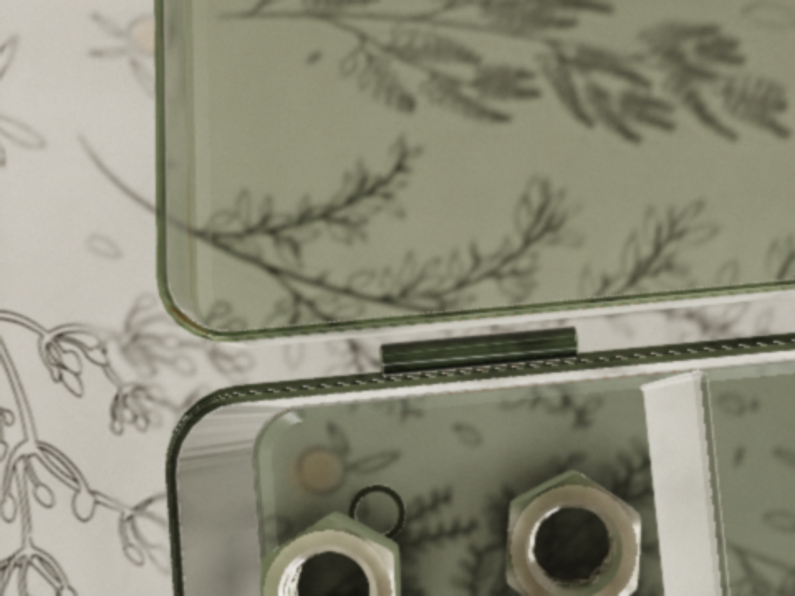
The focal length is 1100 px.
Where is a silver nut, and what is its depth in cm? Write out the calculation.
Location: (625, 520)
Edge pixels: (506, 533), (640, 533)
Span in the image = 640 - 506 = 134 px
Physical span: about 2.3 cm
Distance = focal length * physical span / span in the image = 1100 * 2.3 / 134 = 18.9 cm
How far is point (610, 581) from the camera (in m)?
0.190
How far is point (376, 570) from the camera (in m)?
0.189
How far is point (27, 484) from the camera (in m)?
0.204
